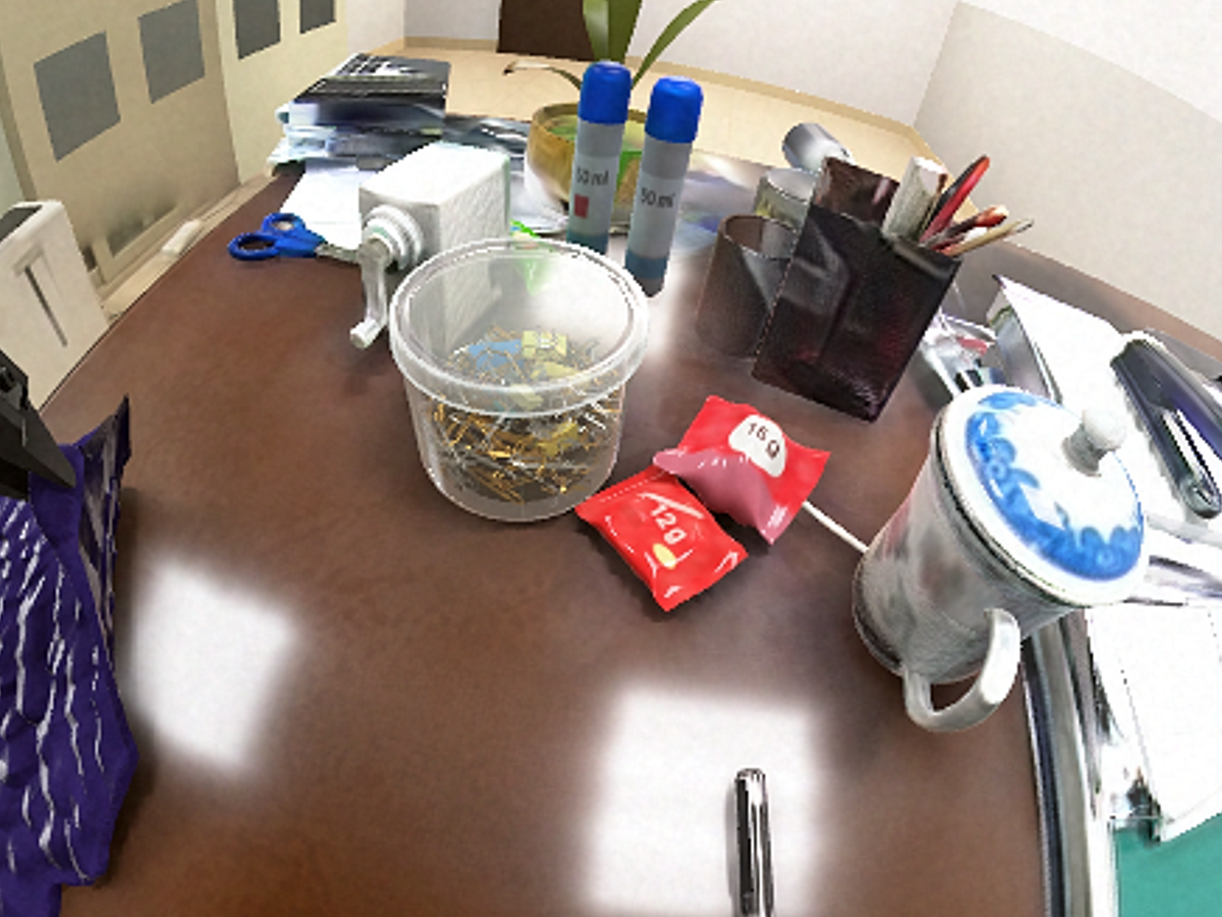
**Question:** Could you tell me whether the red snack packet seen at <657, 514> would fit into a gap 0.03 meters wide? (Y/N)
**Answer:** N

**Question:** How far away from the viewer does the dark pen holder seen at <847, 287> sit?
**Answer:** 0.271 meters

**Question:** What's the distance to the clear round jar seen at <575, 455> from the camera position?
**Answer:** 0.220 meters

